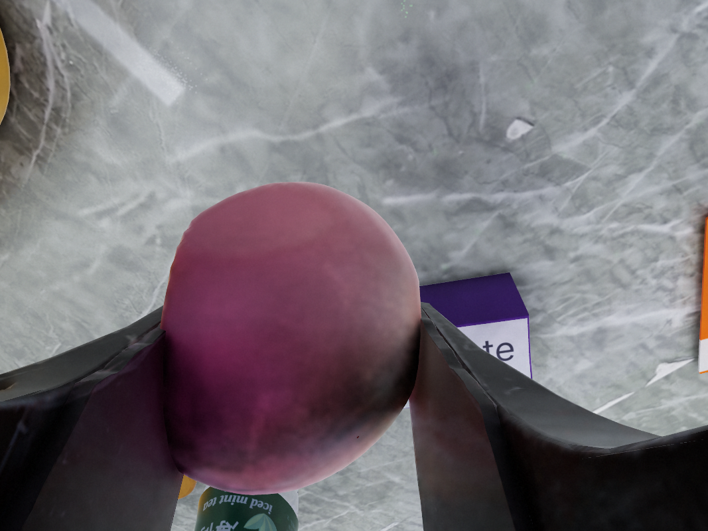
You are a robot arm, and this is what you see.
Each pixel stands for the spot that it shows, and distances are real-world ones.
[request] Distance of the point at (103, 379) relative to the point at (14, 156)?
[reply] roughly 22.9 centimeters
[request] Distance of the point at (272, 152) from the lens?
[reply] roughly 26.3 centimeters
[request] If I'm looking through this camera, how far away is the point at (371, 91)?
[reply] roughly 25.0 centimeters
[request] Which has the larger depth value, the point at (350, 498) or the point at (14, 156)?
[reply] the point at (350, 498)
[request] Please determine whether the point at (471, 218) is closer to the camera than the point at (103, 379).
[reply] no
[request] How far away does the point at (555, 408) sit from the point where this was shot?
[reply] roughly 8.1 centimeters
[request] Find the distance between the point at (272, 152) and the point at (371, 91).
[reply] roughly 5.3 centimeters
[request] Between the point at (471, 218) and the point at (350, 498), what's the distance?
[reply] roughly 21.9 centimeters
